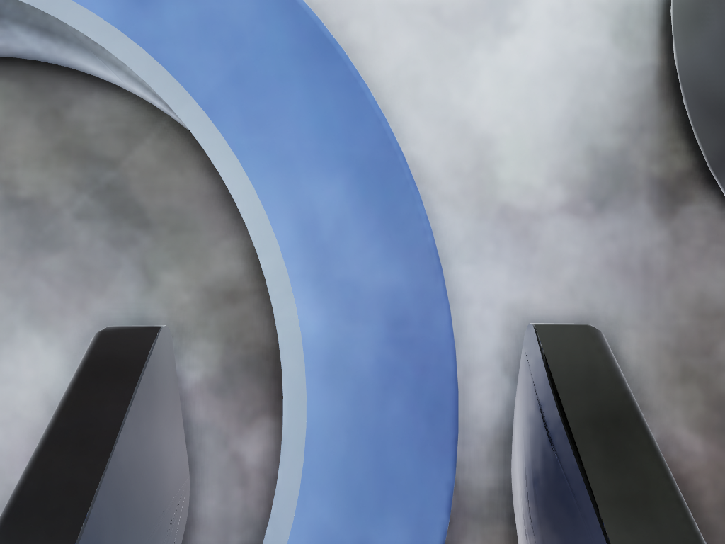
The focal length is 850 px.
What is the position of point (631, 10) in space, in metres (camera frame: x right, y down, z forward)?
(0.032, -0.031, 0.100)

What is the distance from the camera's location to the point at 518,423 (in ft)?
0.26

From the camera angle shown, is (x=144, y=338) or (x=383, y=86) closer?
(x=144, y=338)

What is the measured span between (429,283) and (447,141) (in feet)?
0.10

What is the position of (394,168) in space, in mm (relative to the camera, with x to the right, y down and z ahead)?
(3, -9, 73)

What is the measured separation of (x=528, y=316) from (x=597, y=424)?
0.04 m

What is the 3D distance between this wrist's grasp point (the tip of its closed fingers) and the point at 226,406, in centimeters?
2.1

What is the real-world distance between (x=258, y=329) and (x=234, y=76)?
0.111ft

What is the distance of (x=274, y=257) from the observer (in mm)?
73

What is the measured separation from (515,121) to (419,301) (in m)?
0.04

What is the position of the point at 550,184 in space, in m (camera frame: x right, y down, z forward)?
(0.022, -0.010, 0.099)

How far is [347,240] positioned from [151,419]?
2.2cm

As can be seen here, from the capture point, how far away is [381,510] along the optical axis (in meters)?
0.07

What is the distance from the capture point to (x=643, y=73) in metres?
0.10

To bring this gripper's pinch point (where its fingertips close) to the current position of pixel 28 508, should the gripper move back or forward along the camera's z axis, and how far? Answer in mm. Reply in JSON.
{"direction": "back", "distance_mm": 28}

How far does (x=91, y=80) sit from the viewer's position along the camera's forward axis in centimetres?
10.0

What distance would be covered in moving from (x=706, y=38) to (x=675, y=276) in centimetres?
2.7

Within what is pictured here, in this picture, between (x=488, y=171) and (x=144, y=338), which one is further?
(x=488, y=171)

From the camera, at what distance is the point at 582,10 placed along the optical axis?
10.0cm

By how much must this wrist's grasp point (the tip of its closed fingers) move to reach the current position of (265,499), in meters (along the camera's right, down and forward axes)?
(-0.010, 0.013, 0.014)

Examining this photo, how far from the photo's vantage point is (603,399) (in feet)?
0.21

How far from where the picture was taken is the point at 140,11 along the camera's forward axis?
7.5 centimetres

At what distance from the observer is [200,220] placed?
99 millimetres

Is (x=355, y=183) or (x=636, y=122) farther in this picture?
(x=636, y=122)

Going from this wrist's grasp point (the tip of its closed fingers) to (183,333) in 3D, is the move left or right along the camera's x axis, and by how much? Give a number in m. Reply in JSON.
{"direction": "left", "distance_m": 0.020}
